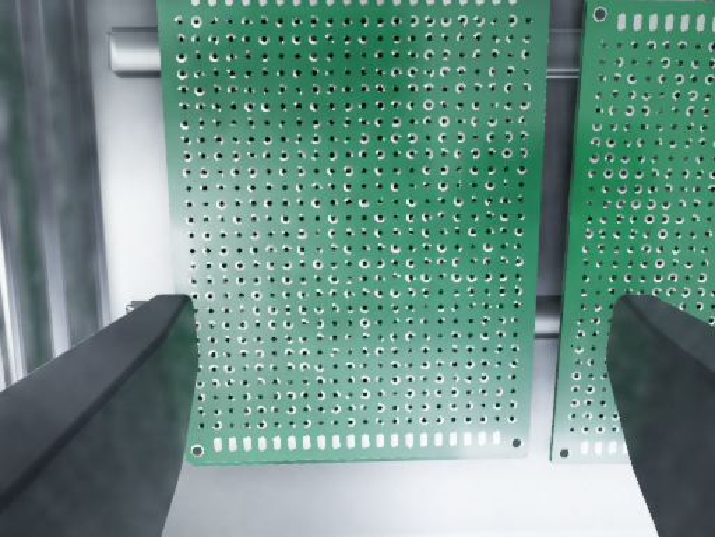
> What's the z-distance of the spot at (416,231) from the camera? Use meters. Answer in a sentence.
I'd say 0.134m.
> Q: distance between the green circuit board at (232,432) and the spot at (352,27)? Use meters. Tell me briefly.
Somewhere around 0.070m.
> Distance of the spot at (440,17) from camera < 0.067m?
Nope
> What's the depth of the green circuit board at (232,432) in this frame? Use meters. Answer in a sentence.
It's 0.141m away.
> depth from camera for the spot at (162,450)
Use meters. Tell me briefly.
Somewhere near 0.088m.
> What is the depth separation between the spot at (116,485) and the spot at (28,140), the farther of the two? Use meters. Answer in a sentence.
The gap is 0.049m.
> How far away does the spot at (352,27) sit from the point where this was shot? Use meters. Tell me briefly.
Estimated at 0.126m.
